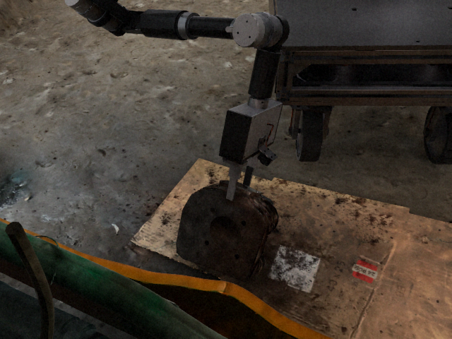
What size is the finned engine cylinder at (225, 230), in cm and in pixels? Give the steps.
True span: about 17.7 cm
Edge pixels: (211, 268), (243, 184)
Apparent span = sqrt((243 - 211)^2 + (268 - 184)^2) = 90 px
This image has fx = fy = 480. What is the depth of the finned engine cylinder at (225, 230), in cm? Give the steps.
Distance = focal length * true span / apparent span = 480 * 17.7 / 90 = 94.4 cm
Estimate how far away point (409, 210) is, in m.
1.09
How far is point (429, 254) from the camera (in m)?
0.97
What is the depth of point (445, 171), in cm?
116.5
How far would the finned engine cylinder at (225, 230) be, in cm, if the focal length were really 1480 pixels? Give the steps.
Distance = focal length * true span / apparent span = 1480 * 17.7 / 90 = 291.1 cm
